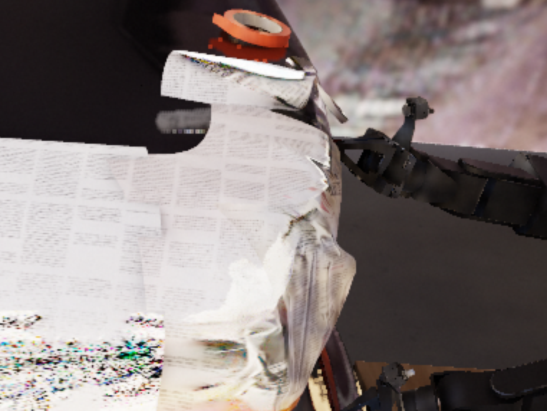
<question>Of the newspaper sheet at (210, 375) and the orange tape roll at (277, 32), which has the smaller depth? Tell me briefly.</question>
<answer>Looks like the newspaper sheet.</answer>
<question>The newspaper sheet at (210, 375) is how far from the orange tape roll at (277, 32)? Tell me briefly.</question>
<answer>Approximately 2.7 ft.</answer>
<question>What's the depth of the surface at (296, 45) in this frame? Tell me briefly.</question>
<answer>About 16.2 ft from the camera.</answer>
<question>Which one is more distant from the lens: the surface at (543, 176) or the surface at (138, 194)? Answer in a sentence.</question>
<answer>The surface at (543, 176) is further.</answer>
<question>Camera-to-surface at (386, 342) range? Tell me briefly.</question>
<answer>Roughly 22.0 ft from the viewpoint.</answer>
